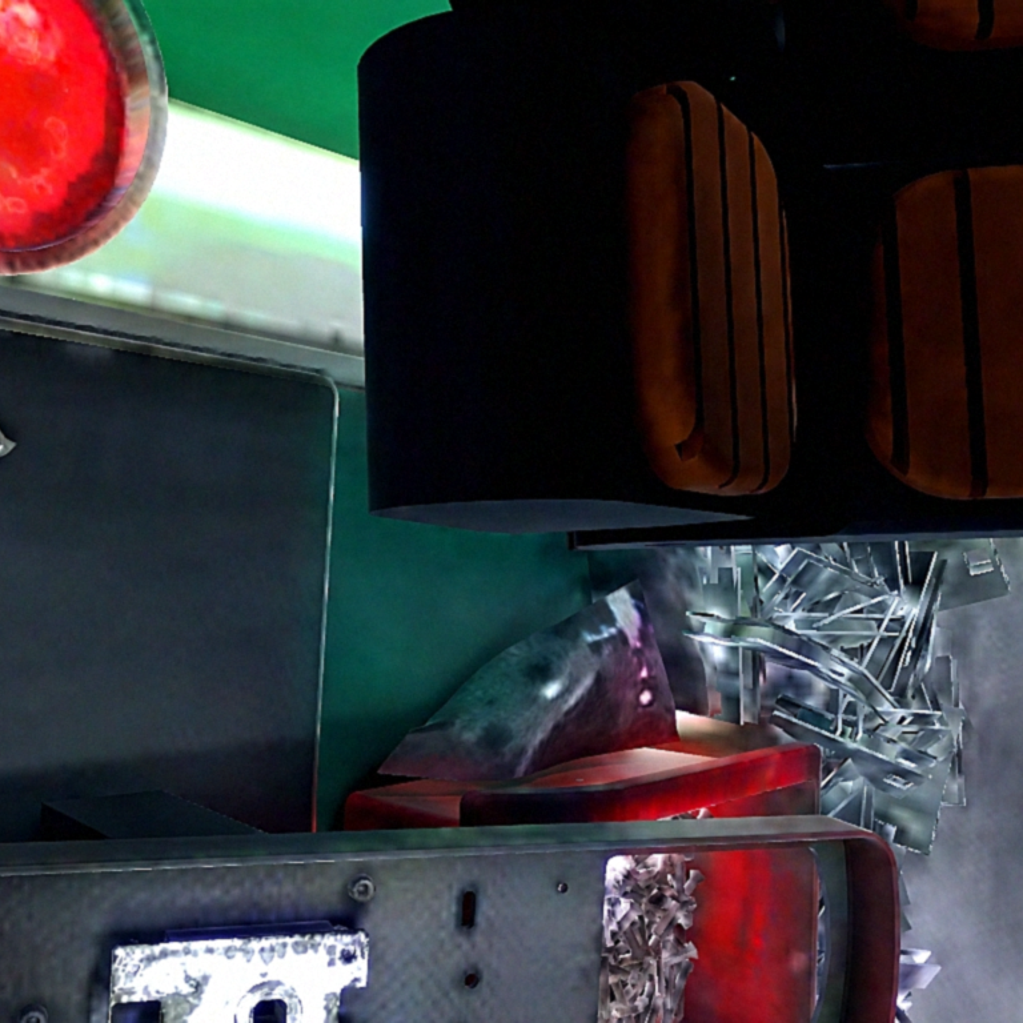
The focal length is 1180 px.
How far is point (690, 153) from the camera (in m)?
0.049
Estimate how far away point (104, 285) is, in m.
0.281
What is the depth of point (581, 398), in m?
0.046
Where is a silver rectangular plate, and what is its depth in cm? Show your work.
Location: (239, 981)
Opposite edges: (110, 971), (367, 971)
Span in pixels = 367 − 110 = 257 px
Real span ≈ 5.6 cm
Depth = focal length × real span ÷ span in pixels = 1180 × 5.6 ÷ 257 = 25.7 cm
